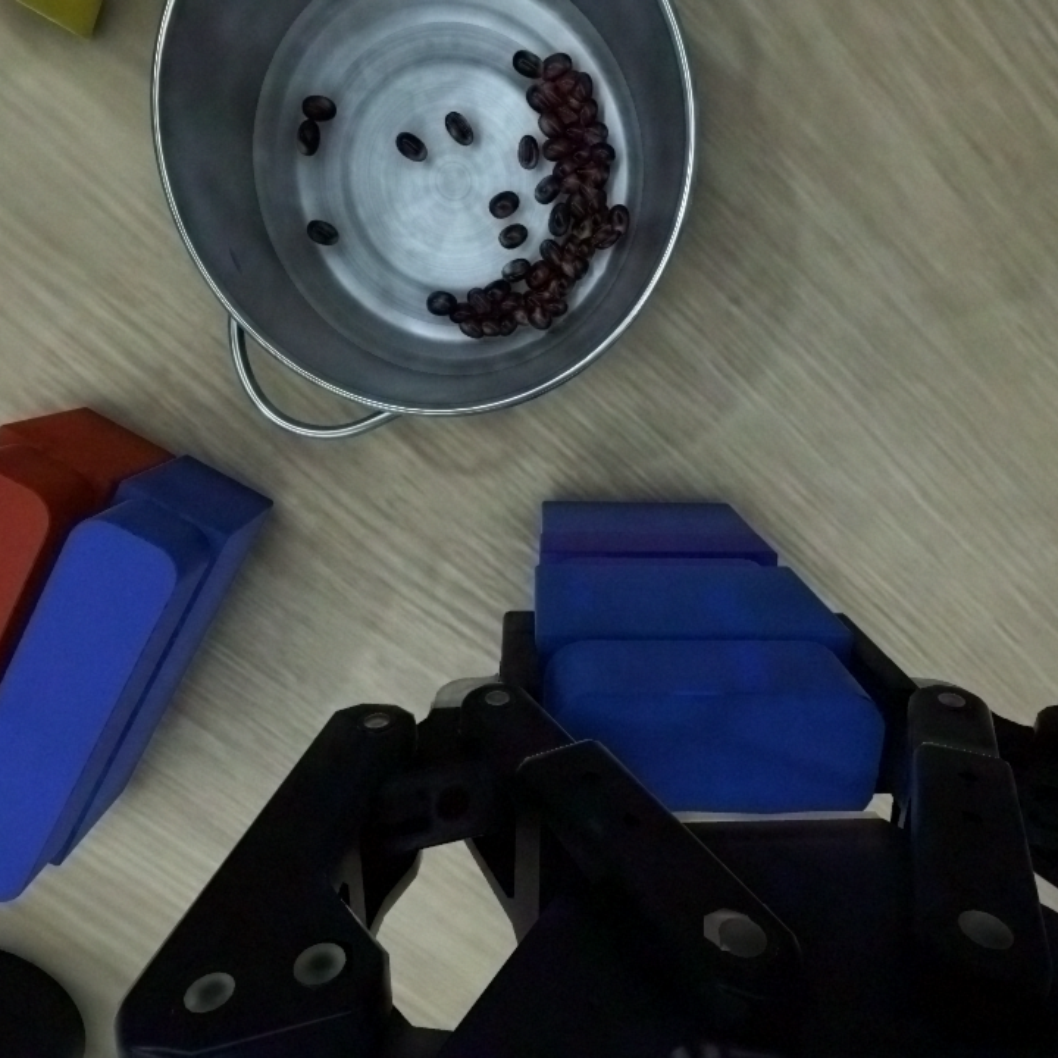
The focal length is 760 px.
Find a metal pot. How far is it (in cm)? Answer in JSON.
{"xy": [253, 241], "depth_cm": 20.4}
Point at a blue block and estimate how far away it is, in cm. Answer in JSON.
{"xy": [131, 575], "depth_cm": 19.1}
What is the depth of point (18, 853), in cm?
21.2
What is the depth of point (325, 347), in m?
0.203
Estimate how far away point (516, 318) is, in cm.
22.8
